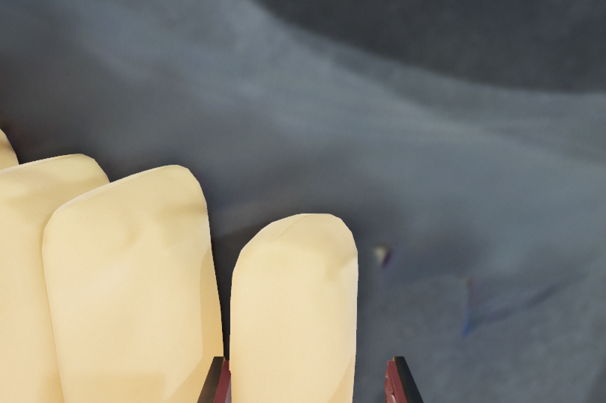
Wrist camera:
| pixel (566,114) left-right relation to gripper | right |
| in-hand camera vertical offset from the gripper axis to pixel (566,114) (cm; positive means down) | -8.5 |
